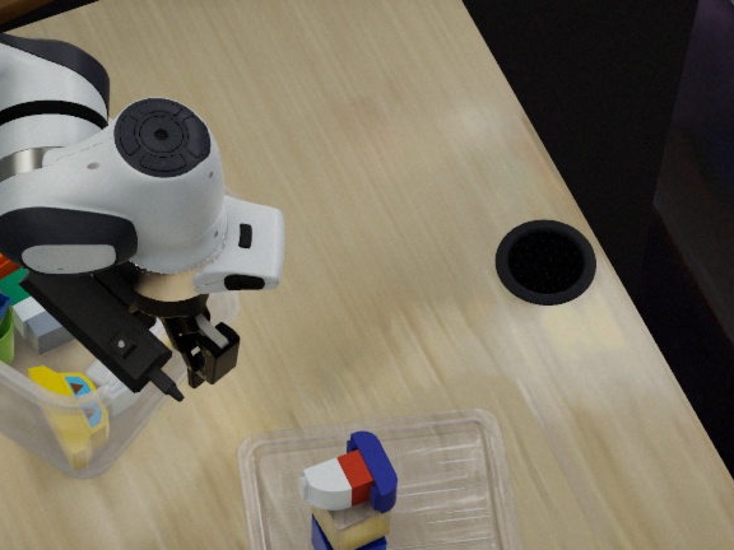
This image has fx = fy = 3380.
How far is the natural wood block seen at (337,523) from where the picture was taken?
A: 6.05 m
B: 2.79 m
B: 2.79 m
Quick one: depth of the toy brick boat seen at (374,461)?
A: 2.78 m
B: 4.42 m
A: 2.78 m
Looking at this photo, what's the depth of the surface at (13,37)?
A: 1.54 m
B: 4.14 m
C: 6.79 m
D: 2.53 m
D: 2.53 m
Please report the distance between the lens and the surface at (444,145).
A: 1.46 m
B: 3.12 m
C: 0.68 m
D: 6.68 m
B: 3.12 m
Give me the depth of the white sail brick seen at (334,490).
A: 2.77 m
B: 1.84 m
A: 2.77 m
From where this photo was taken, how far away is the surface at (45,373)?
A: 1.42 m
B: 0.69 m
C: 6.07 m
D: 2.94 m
D: 2.94 m
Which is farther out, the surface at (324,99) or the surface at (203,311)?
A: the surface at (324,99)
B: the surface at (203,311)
A: the surface at (324,99)
